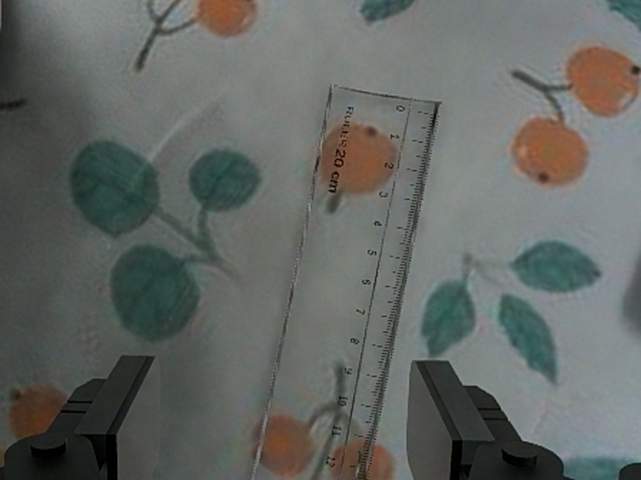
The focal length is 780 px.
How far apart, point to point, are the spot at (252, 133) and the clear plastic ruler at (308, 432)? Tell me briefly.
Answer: 10.2 centimetres
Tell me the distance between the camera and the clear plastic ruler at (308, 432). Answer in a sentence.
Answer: Its depth is about 25.5 centimetres.
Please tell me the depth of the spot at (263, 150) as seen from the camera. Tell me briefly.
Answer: About 26.8 centimetres.
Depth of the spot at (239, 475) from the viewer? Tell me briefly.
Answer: Estimated at 25.7 centimetres.
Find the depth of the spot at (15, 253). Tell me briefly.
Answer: Looks like 27.0 centimetres.
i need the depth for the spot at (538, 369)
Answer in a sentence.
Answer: I'd say 25.5 centimetres.
